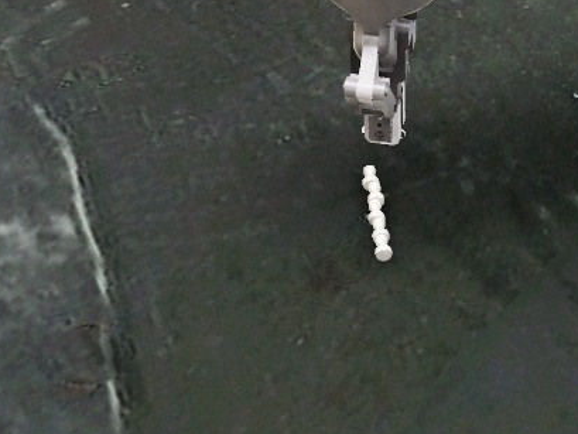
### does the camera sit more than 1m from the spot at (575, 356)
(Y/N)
Y

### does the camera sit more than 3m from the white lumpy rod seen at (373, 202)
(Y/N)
N

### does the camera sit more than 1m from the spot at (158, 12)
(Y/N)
Y

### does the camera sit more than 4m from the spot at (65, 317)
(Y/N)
N

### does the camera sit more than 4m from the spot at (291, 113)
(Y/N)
N

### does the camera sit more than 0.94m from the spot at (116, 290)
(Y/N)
Y

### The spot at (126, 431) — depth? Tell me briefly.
The spot at (126, 431) sits about 1.85m away.

